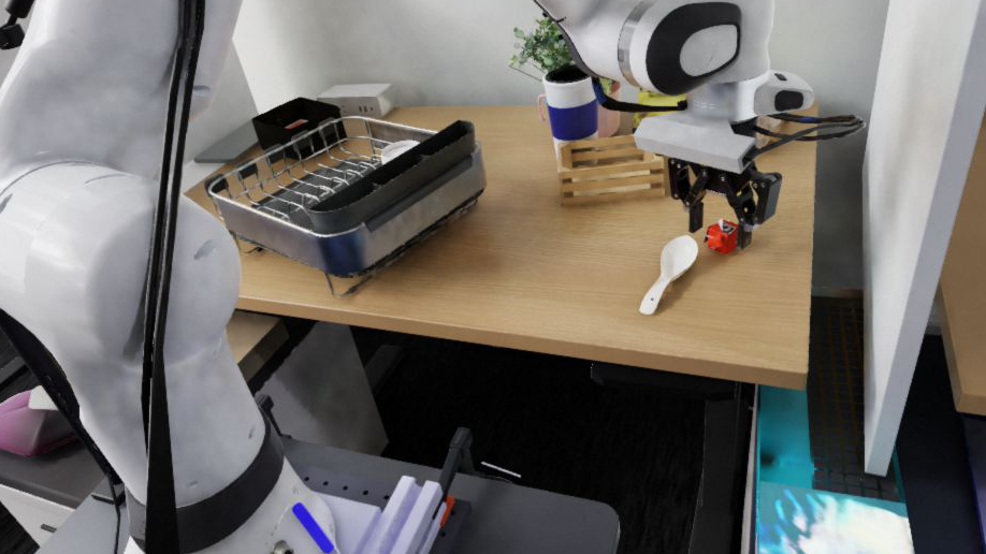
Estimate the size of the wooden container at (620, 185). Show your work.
Actual size ≈ 15.7 cm
Edge pixels: (557, 174), (663, 164)
Apparent size = √((663 − 557)² + (174 − 164)²) = 106 px
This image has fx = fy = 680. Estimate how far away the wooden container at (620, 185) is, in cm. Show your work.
Distance from the camera = focal length × actual size / apparent size = 680 × 15.7 / 106 = 100.7 cm
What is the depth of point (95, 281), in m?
0.335
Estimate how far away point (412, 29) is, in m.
1.535
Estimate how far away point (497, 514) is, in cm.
68.6
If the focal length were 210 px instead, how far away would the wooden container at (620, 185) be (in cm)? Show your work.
Distance from the camera = focal length × actual size / apparent size = 210 × 15.7 / 106 = 31.1 cm
